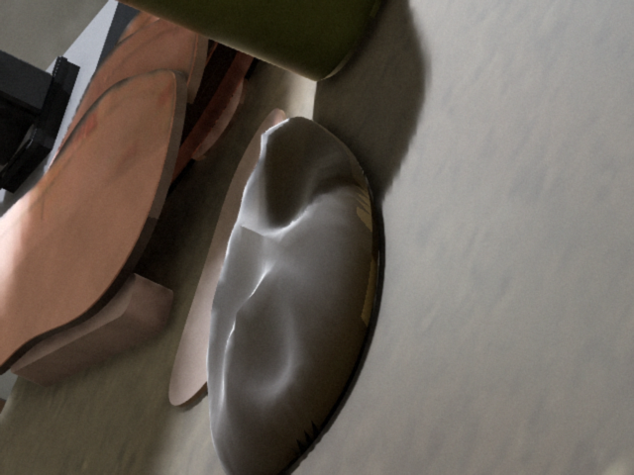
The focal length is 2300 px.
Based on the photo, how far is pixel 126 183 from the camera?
3.029 ft

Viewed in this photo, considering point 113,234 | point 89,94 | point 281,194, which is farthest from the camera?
point 89,94

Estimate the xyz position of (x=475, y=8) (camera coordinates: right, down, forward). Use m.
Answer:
(0.051, -0.073, 0.736)

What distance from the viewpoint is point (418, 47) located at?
771 mm

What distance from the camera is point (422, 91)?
748 millimetres

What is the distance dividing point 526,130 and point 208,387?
0.596ft

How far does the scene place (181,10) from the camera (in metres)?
0.817

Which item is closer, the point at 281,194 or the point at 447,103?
the point at 447,103

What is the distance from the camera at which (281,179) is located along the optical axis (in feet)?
2.619

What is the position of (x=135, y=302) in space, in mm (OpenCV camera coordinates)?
(-71, 25, 900)

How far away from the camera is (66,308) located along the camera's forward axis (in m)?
0.959

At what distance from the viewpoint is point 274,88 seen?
2.987 ft

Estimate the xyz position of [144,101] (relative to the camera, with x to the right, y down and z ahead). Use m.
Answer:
(-0.070, -0.055, 0.929)

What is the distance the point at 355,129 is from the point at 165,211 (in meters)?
0.205

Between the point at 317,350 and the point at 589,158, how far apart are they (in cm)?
13.3

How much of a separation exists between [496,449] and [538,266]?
0.054 m

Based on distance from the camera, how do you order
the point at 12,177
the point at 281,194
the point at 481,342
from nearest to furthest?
1. the point at 481,342
2. the point at 281,194
3. the point at 12,177

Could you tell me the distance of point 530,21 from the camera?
0.686 meters

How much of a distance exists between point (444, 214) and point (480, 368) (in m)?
0.085

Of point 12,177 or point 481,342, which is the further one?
point 12,177

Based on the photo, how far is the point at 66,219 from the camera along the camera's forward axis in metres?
0.984

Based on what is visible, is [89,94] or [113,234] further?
[89,94]

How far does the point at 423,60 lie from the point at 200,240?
0.599 ft
